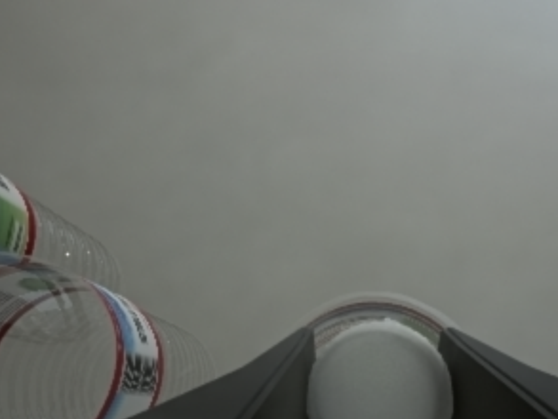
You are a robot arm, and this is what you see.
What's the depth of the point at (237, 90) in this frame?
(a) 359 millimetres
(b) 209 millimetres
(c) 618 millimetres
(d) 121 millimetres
a
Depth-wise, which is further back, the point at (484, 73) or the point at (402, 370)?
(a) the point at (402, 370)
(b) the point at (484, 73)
b
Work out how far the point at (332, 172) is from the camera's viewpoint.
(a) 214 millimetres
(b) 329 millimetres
b
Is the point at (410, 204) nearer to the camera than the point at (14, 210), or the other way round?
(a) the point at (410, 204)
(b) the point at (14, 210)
b
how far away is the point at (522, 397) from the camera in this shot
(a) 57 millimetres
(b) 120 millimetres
a
